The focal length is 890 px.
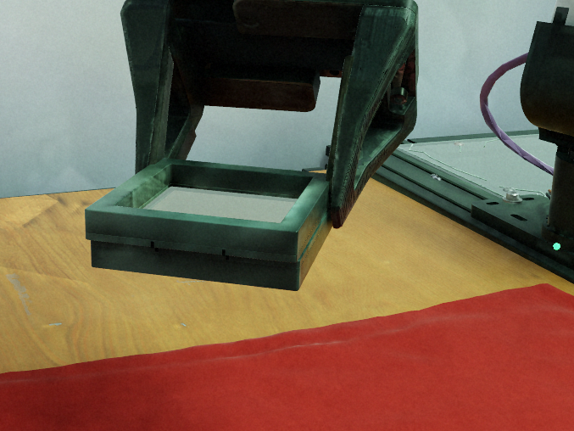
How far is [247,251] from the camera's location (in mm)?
271

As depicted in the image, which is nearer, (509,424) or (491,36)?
(509,424)

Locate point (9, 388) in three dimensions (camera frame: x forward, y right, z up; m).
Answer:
(0.408, -0.126, -0.078)

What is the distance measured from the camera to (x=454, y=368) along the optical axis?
444mm

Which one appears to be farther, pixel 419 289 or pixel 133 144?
pixel 133 144

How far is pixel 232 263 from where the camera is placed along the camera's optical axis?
0.276 m

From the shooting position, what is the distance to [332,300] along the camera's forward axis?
52.9 centimetres

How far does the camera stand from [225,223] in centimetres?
27.1

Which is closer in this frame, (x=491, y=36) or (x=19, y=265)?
(x=19, y=265)

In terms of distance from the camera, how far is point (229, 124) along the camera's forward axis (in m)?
0.821

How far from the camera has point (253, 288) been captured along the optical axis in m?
0.544

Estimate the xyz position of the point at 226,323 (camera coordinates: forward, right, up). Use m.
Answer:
(0.494, -0.033, -0.060)

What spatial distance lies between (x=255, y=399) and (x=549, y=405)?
137 millimetres

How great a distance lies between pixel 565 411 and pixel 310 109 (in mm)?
181

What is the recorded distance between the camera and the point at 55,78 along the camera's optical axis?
743mm

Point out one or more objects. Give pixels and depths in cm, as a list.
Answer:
- dark green box [182, 229]: 27.4 cm

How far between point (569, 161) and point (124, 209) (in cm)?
38.6

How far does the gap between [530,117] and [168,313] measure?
0.271 metres
